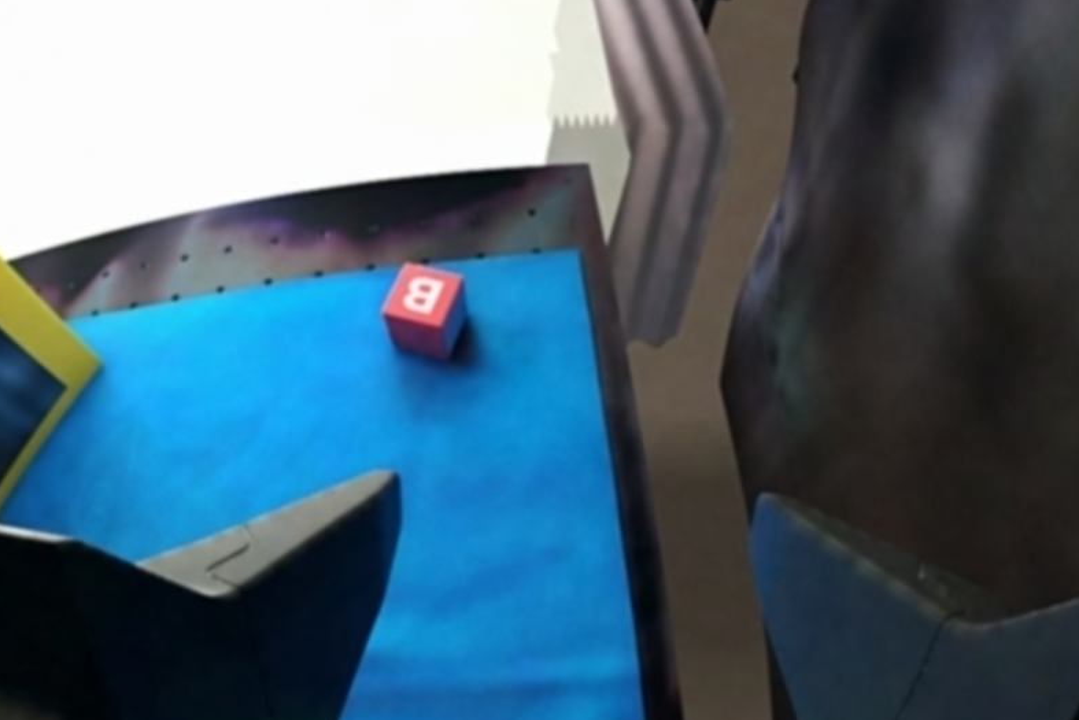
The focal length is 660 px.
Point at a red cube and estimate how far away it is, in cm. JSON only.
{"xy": [433, 328], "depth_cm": 28.8}
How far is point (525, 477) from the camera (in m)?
0.29
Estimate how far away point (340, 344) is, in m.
0.32
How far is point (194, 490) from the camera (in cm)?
28.6
